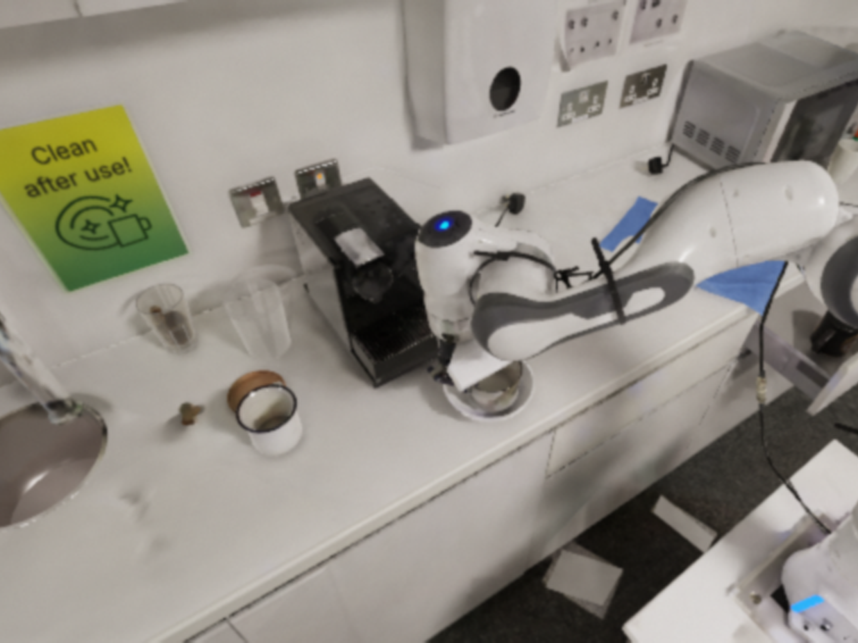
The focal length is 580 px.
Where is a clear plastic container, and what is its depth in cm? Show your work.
Position in the image: (263, 322)
Edge pixels: (248, 278), (263, 360)
Size in pixels = sqrt((263 - 248)^2 + (360 - 278)^2) = 83 px
Physical size: about 15.3 cm
Distance = focal length * physical size / size in pixels = 580 * 15.3 / 83 = 106.9 cm
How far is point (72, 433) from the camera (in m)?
1.06
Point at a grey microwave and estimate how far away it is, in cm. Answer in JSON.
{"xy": [815, 102], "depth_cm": 140.1}
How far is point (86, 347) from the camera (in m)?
1.07
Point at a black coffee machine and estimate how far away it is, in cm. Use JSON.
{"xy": [354, 222], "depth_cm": 98.7}
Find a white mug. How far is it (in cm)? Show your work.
Position in the image: (269, 411)
Edge pixels: (252, 389), (293, 446)
Size in pixels = sqrt((293 - 252)^2 + (446 - 389)^2) = 70 px
Physical size: about 11.5 cm
Distance = focal length * physical size / size in pixels = 580 * 11.5 / 70 = 95.3 cm
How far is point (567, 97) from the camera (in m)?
1.35
